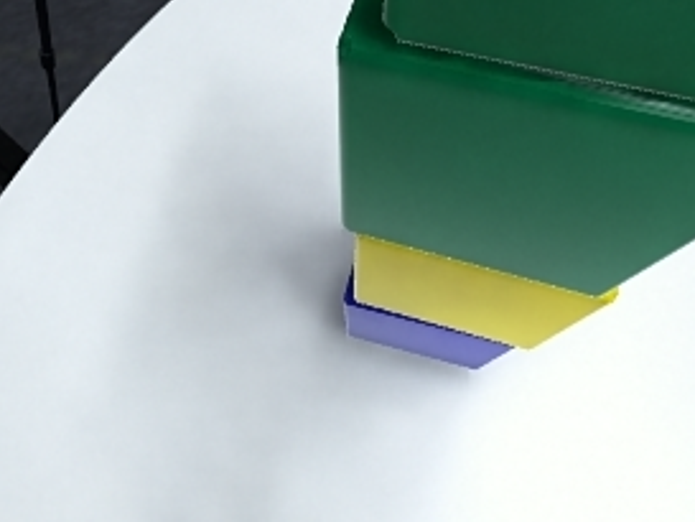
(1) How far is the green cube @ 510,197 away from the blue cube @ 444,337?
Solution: 8.9 centimetres.
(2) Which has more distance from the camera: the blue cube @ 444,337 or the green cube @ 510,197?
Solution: The blue cube.
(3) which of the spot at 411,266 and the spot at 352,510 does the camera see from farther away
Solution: The spot at 352,510.
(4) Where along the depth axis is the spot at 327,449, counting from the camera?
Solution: 17.8 centimetres.
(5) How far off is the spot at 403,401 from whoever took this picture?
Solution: 18.2 centimetres.
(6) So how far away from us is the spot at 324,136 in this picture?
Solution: 21.6 centimetres.
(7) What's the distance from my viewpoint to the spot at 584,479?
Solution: 17.4 centimetres.
